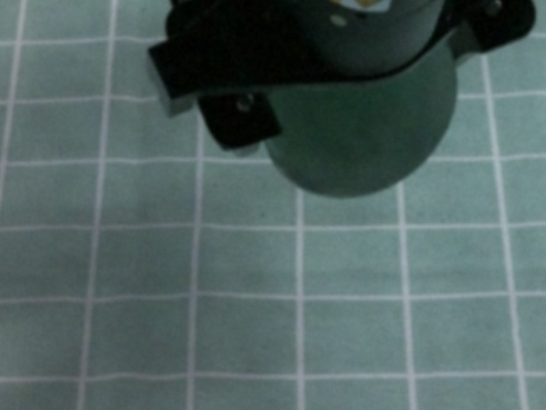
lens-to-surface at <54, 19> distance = 128.5 centimetres
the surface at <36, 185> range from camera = 117.7 centimetres
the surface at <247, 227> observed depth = 115.1 centimetres
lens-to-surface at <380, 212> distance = 115.9 centimetres
